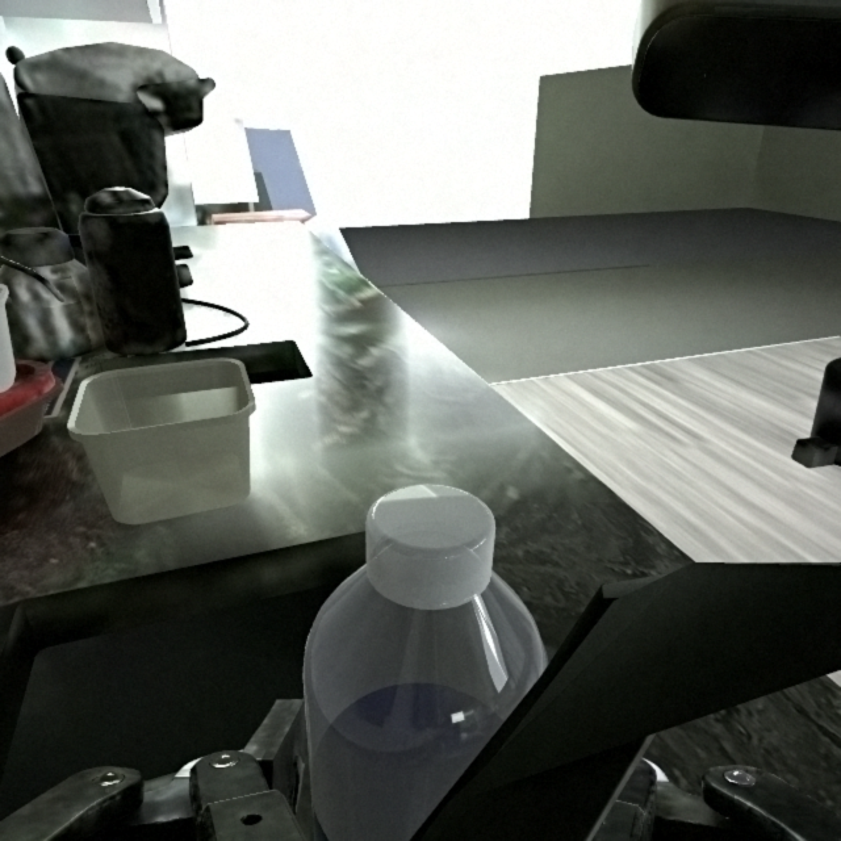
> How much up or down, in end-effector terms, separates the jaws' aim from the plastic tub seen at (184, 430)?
10.2 cm up
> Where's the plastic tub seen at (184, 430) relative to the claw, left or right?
left
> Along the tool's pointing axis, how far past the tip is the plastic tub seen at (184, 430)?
24.0 cm
